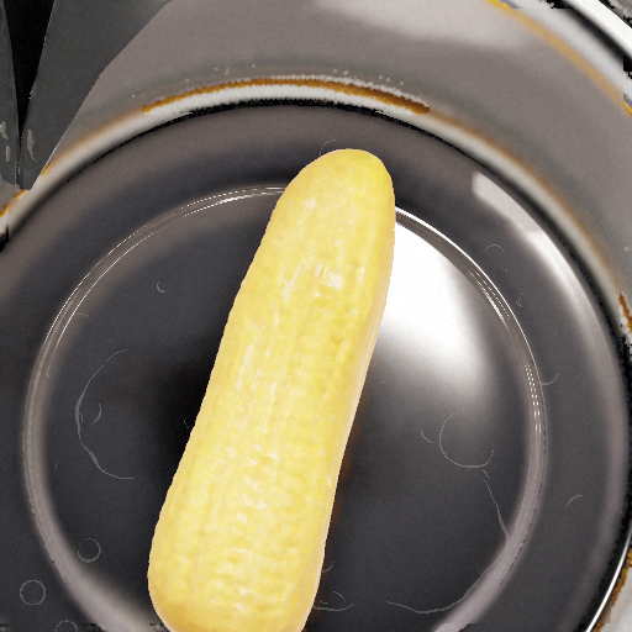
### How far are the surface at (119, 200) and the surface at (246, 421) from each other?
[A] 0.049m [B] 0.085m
[B] 0.085m

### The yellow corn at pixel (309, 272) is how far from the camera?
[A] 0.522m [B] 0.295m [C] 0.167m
[A] 0.522m

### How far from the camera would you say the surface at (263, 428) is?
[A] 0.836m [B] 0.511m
[B] 0.511m

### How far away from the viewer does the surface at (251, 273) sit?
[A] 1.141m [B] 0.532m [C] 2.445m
[B] 0.532m

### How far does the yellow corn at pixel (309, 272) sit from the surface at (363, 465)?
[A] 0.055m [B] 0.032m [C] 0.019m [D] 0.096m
[A] 0.055m

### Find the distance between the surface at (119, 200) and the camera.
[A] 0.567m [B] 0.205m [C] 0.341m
[A] 0.567m

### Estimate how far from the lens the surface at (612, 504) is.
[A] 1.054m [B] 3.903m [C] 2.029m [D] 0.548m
[D] 0.548m

